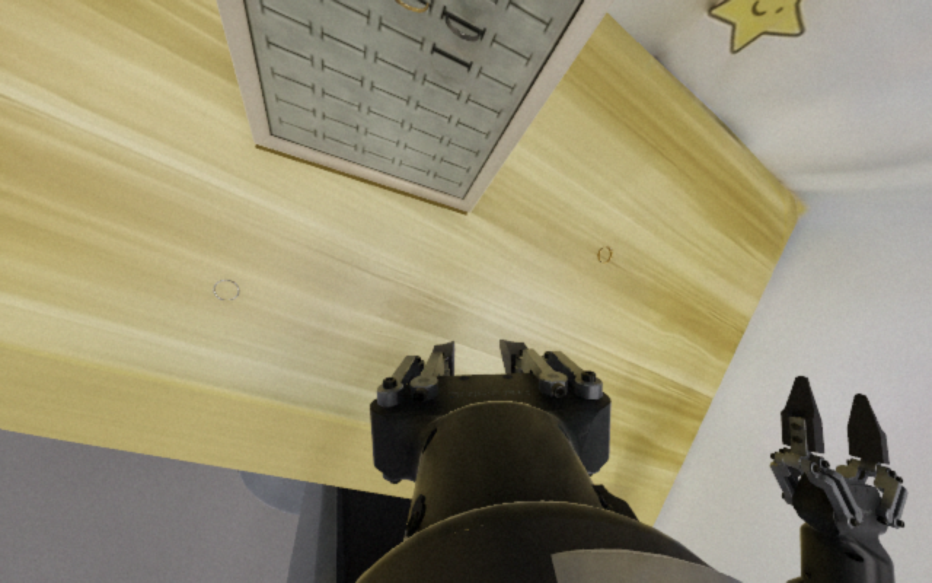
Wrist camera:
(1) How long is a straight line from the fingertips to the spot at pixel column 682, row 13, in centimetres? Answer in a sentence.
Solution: The spot at pixel column 682, row 13 sits 39.7 cm from the gripper's fingertips.
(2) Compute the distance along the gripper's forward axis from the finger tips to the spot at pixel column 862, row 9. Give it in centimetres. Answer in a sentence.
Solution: Looking down the gripper's axis, the fingertips are behind the spot at pixel column 862, row 9 by 4.7 cm.
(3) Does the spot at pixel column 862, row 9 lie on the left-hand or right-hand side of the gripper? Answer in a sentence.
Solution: To grasp the spot at pixel column 862, row 9, the jaws have to slide right.
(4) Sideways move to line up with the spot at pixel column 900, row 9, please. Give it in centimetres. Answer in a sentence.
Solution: The horizontal offset in the image from the tool tip to the spot at pixel column 900, row 9 is 33.5 cm right.
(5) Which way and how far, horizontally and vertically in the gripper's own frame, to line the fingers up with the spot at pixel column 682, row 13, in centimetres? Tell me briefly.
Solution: Go 21.5 cm right and 31.2 cm up.
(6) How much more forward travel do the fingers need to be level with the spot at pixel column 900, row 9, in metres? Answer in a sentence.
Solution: In the gripper's forward direction, the gap from the tips to the spot at pixel column 900, row 9 measures 0.035 m.
